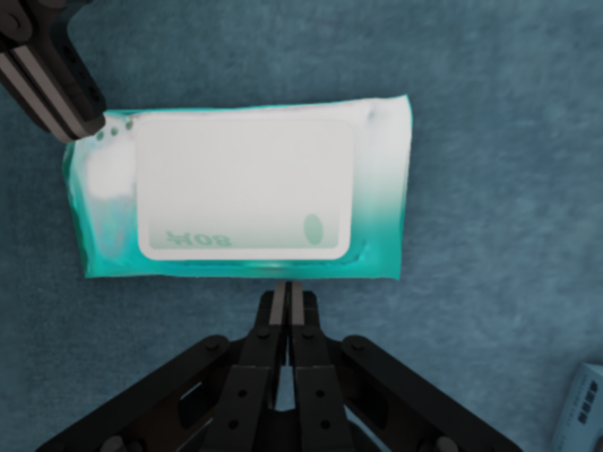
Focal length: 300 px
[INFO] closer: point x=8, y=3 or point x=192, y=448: Point x=192, y=448
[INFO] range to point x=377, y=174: 14.7 cm
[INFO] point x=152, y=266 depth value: 15.8 cm
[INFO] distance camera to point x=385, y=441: 9.9 cm
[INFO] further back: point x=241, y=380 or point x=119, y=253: Point x=119, y=253
